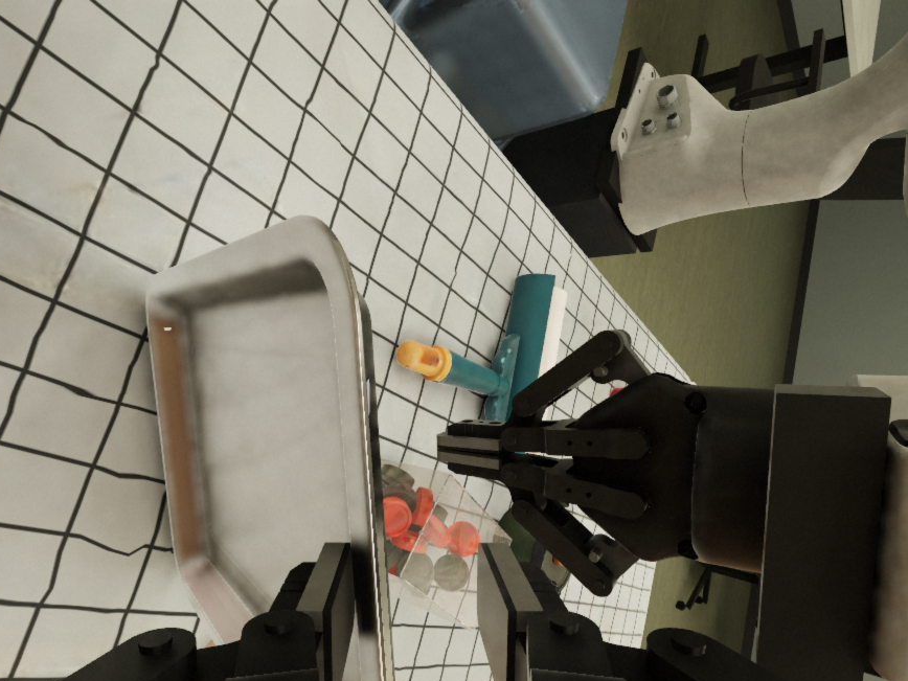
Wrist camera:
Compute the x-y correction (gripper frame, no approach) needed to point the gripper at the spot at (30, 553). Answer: Left: 195mm and down: 52mm.
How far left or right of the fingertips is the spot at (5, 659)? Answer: Left: 205mm.
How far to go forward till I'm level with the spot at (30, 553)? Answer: Approximately 147mm.
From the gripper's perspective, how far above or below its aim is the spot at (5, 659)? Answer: Down: 103mm.
